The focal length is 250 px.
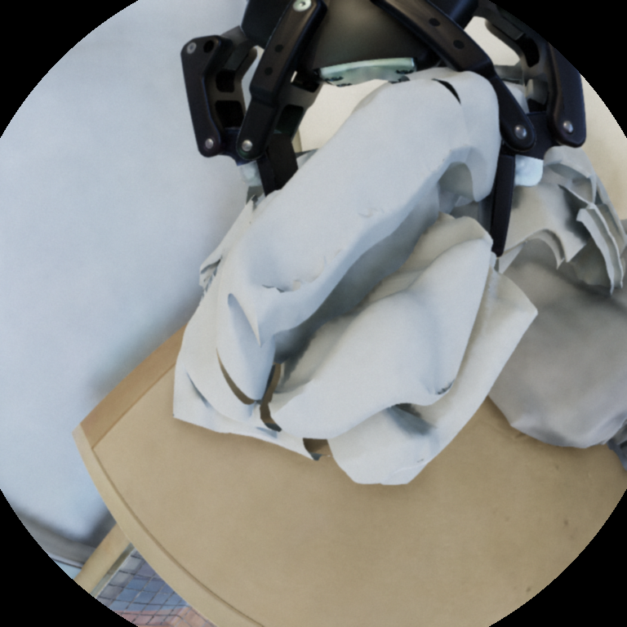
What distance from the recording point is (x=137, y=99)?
0.488 feet

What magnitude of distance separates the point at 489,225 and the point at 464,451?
0.114 meters

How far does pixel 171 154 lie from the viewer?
219 mm

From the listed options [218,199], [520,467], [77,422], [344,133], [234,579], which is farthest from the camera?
[218,199]

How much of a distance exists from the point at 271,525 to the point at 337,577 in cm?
4.2

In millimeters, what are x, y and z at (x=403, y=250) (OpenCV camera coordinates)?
(29, -21, 75)

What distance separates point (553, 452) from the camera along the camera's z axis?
0.079m

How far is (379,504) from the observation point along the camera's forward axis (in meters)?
0.092

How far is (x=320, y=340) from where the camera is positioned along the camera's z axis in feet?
0.208

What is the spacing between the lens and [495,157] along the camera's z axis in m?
0.048

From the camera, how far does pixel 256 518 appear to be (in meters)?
0.091

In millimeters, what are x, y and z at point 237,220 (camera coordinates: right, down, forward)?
(-38, -48, 116)

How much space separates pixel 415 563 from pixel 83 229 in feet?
1.120

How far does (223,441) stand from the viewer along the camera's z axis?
131 mm

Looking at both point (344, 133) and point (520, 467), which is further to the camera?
point (520, 467)

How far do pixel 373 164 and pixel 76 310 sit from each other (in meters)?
0.275
